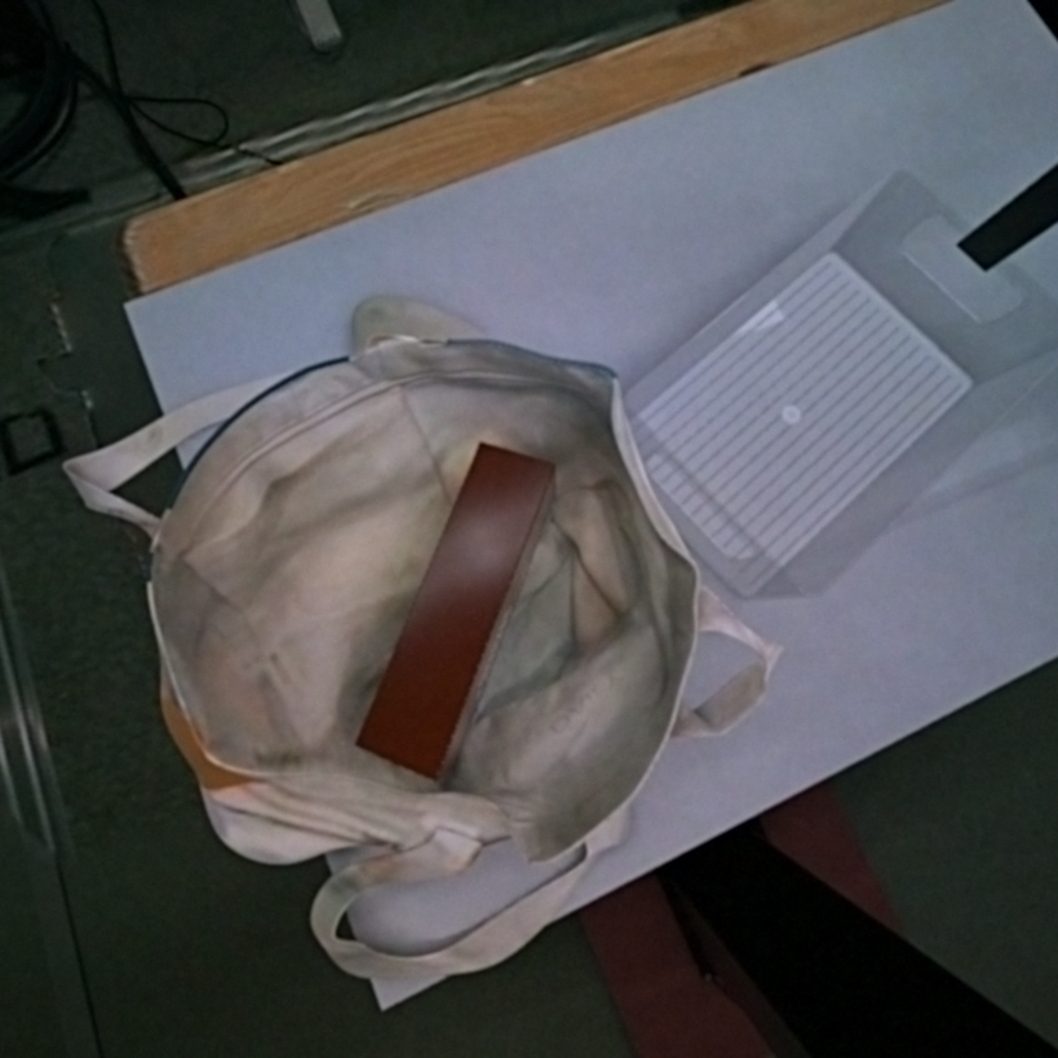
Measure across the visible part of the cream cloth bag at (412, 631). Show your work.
True size ~ 27.8 cm
Edges: (191, 766), (651, 487)
Apparent size = sqrt((651 - 191)**2 + (766 - 487)**2) = 538 px
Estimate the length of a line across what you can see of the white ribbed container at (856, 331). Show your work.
True size ~ 16.0 cm
Edges: (745, 292), (935, 485)
Apparent size = sqrt((935 - 745)**2 + (485 - 292)**2) = 271 px
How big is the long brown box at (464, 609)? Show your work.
True size ~ 18.0 cm
Edges: (400, 767), (528, 456)
Apparent size = sqrt((528 - 400)**2 + (767 - 456)**2) = 336 px
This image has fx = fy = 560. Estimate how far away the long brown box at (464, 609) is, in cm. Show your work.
Depth = focal length * true size / apparent size = 560 * 18.0 / 336 = 30.0 cm
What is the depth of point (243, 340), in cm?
40.6
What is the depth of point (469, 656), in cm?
29.3
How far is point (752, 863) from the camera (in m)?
0.803
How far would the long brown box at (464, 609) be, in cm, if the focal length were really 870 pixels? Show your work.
Depth = focal length * true size / apparent size = 870 * 18.0 / 336 = 46.6 cm
